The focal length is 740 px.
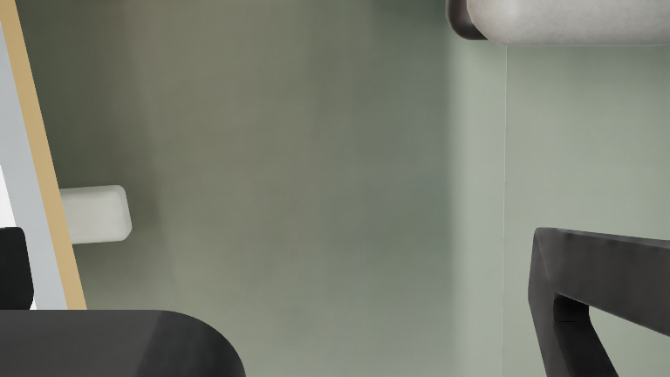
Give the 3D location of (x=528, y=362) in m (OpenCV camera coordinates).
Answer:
(0.244, 0.220, 0.930)

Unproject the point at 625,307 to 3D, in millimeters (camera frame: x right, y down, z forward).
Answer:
(36, 15, 92)

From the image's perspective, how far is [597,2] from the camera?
573 mm

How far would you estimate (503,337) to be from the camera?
3.009 feet

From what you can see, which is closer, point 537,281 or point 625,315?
point 625,315

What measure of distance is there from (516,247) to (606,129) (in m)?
0.170

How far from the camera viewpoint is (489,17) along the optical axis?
0.591 m

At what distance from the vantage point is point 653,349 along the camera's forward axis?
3.019 feet

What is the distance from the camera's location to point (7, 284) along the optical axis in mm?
123

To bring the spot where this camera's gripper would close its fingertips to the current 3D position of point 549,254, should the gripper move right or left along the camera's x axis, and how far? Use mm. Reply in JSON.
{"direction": "right", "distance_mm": 45}

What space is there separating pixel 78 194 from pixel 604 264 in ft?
2.608

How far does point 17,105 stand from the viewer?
23.7 cm

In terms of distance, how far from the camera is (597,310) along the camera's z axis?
2.957 ft

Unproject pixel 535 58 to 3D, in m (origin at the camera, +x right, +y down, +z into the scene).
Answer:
(0.215, -0.140, 0.790)

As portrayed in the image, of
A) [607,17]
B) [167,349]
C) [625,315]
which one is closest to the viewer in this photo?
[167,349]

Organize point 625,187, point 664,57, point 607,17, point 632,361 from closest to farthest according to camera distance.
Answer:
1. point 607,17
2. point 664,57
3. point 625,187
4. point 632,361

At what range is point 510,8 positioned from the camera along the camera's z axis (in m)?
0.579

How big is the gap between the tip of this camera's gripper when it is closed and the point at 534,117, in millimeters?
726

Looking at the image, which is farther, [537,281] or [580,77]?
[580,77]

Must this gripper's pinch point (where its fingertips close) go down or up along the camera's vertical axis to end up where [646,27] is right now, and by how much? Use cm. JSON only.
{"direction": "up", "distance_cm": 14.1}

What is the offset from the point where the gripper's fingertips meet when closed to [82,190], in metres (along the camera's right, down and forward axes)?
(-0.275, -0.011, 0.700)

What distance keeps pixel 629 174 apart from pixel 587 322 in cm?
77.8

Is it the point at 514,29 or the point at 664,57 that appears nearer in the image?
the point at 514,29

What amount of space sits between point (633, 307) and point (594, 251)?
13mm

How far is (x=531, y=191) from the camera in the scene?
846 mm

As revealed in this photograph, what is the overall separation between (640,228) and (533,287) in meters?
0.799
